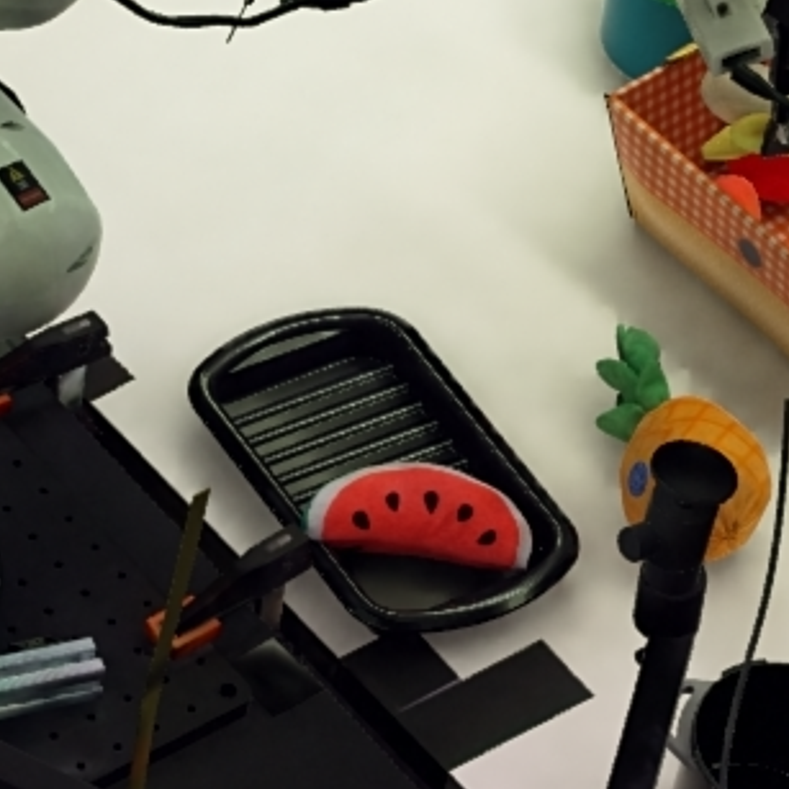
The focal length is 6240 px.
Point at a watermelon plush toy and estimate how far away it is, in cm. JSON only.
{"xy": [430, 520], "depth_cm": 360.1}
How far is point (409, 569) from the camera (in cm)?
362.9
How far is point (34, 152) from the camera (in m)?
3.180
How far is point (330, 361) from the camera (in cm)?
373.8
